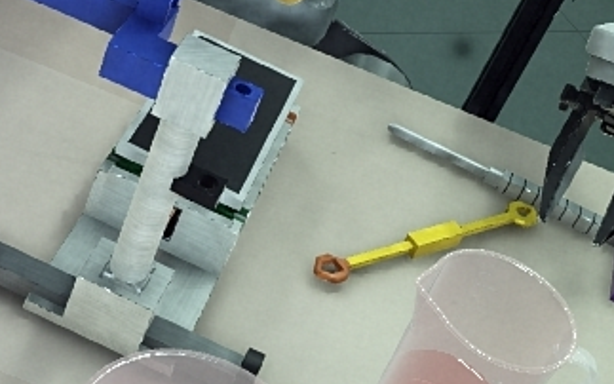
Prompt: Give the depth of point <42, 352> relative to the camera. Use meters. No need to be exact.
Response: about 0.65 metres

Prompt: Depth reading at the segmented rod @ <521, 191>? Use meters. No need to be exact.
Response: about 0.87 metres

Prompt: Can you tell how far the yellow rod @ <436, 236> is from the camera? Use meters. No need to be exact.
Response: about 0.80 metres

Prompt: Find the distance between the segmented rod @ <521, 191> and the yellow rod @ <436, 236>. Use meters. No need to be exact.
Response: about 0.10 metres

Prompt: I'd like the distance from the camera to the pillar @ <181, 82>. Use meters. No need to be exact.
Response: about 0.57 metres

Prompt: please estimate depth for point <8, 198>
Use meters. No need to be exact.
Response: about 0.71 metres

